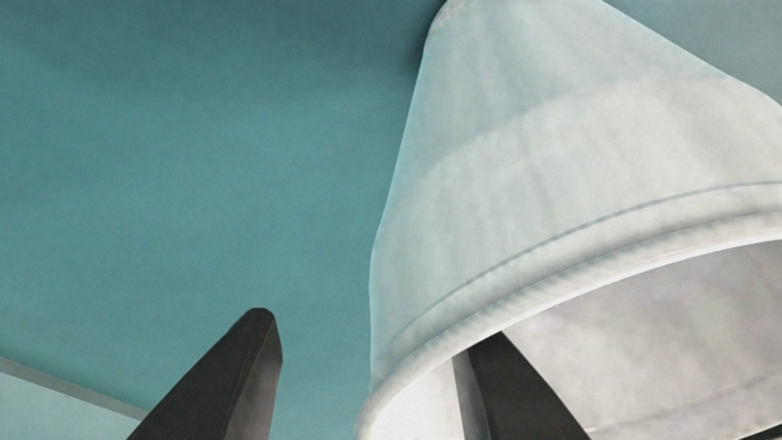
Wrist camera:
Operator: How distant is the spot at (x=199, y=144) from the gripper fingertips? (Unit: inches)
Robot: 3
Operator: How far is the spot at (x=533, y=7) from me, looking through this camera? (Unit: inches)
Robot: 4
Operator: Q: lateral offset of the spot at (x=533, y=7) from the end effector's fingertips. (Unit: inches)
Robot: 1 right
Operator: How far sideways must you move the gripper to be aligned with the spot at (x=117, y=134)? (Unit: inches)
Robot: 2 left
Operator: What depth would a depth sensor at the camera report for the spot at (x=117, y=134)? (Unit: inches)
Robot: 6
